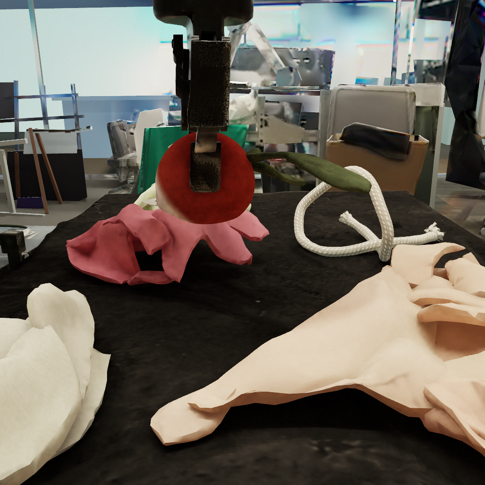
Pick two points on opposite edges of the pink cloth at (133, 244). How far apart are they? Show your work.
Physical size ≈ 20.5 cm
Opposite edges: (67, 240), (249, 251)
Apparent size = √((249 − 67)² + (251 − 240)²) = 182 px
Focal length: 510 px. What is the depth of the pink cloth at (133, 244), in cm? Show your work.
Distance from the camera = focal length × physical size ÷ apparent size = 510 × 20.5 ÷ 182 = 57.4 cm
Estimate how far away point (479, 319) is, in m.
0.324
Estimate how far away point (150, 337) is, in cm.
43.3
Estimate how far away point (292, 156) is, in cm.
38.0
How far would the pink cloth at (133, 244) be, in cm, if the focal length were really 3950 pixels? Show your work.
Distance from the camera = focal length × physical size ÷ apparent size = 3950 × 20.5 ÷ 182 = 444.9 cm
